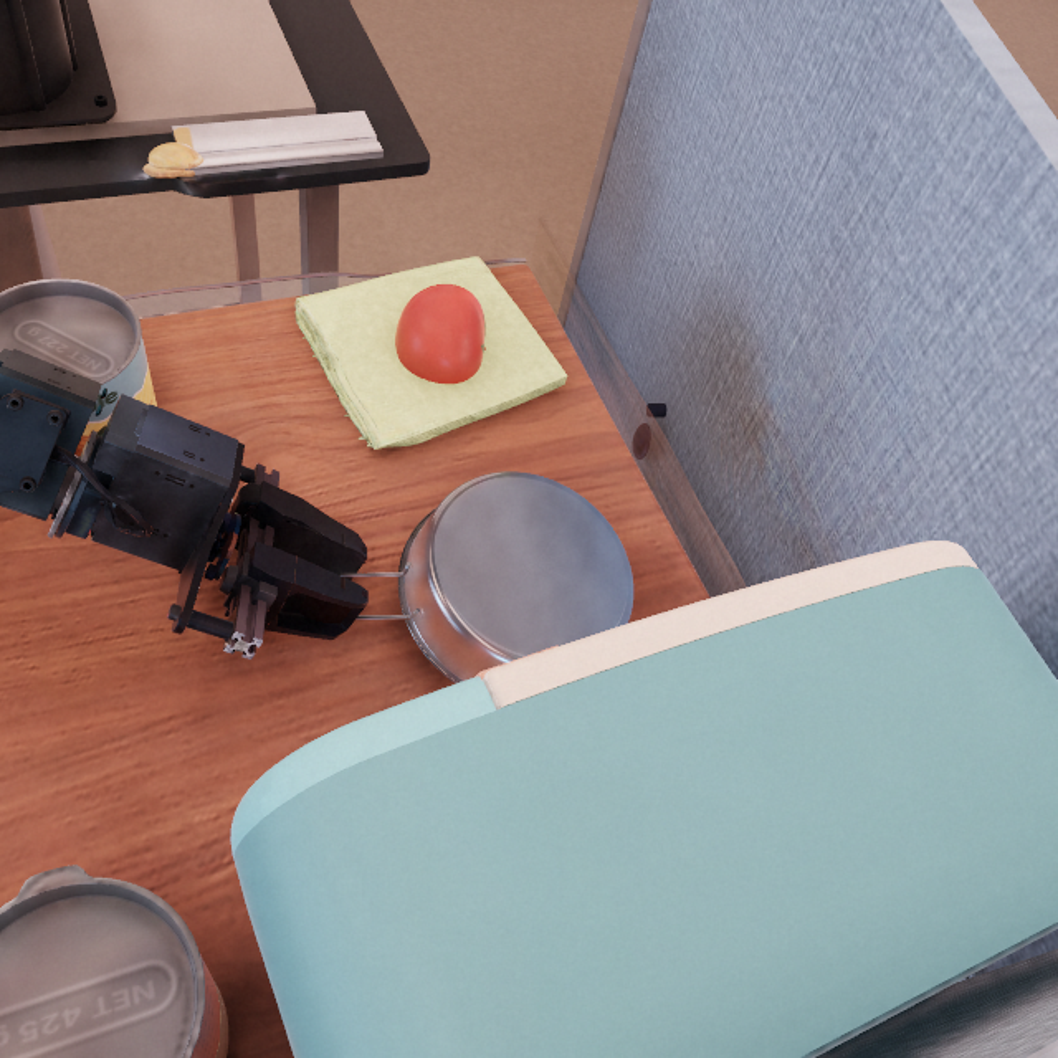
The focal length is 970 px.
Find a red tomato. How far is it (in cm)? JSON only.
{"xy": [438, 331], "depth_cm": 46.5}
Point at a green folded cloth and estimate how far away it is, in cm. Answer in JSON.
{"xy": [354, 341], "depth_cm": 48.2}
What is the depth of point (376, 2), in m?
2.010
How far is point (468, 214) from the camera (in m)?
1.680
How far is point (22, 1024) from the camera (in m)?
0.244
